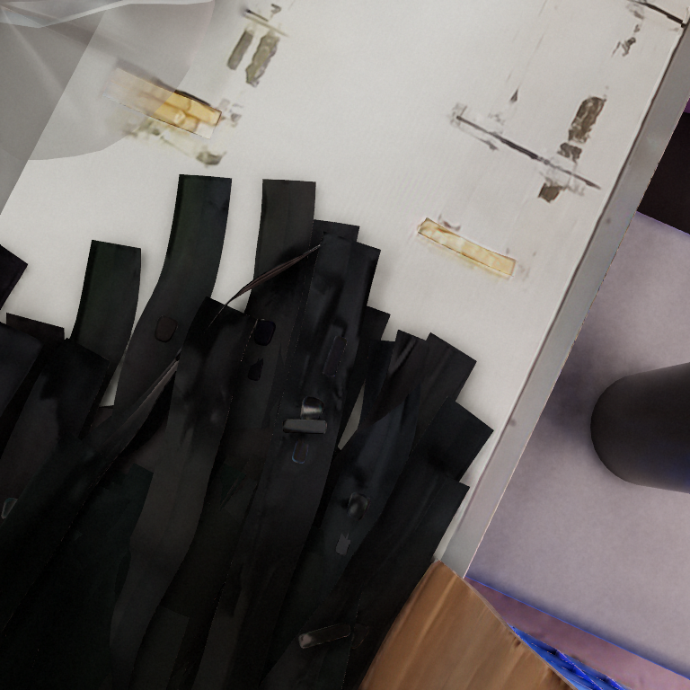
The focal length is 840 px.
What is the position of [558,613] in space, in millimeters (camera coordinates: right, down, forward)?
(241, 303, 949)

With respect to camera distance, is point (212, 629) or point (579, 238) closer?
point (212, 629)

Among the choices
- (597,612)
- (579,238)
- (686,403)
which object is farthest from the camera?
(597,612)

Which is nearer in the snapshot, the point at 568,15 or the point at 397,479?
the point at 397,479

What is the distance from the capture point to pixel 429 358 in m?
0.472

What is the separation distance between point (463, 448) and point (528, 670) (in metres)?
0.192

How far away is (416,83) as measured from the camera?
49.4 cm

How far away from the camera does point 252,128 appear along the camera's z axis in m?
0.490

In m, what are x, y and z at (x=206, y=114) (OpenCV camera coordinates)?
(-0.081, -0.134, 0.488)

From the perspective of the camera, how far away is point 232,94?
0.492 meters

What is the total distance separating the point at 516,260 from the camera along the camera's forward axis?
0.480 meters

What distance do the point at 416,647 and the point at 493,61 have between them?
1.089 feet

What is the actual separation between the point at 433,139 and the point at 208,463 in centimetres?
22.5

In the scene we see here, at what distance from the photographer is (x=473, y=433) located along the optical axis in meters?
0.457

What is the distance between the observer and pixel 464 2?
0.499 meters

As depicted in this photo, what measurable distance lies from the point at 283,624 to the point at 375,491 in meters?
0.085

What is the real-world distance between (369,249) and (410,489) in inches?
5.12

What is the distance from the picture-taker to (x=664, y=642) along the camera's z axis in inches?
37.06

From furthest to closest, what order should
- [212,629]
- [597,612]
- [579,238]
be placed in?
[597,612]
[579,238]
[212,629]

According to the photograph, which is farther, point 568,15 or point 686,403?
point 686,403

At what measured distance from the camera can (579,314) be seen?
483mm

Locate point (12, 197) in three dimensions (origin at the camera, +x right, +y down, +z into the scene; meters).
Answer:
(-0.193, -0.086, 0.486)

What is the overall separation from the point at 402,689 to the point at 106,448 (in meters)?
0.197
